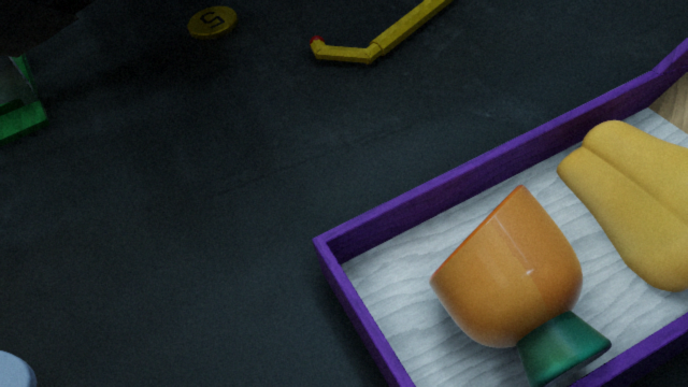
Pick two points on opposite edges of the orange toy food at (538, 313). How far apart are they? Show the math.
Real size ≈ 4.2 cm
Opposite edges: (472, 231), (582, 368)
Apparent size = √((582 - 472)² + (368 - 231)²) = 176 px
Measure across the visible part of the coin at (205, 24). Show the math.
Real size ≈ 2.4 cm
Opposite edges: (189, 30), (236, 15)
Apparent size = √((236 - 189)² + (30 - 15)²) = 49 px
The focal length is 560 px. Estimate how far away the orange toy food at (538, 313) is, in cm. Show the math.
Depth = focal length × real size / apparent size = 560 × 4.2 / 176 = 13.4 cm
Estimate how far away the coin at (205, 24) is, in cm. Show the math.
Depth = focal length × real size / apparent size = 560 × 2.4 / 49 = 27.4 cm
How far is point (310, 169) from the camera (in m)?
0.208
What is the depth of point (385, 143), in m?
0.211
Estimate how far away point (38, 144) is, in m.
0.240
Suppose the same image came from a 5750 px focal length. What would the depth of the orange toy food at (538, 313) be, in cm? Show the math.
Depth = focal length × real size / apparent size = 5750 × 4.2 / 176 = 137.2 cm
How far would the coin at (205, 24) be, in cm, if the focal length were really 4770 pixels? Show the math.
Depth = focal length × real size / apparent size = 4770 × 2.4 / 49 = 233.6 cm
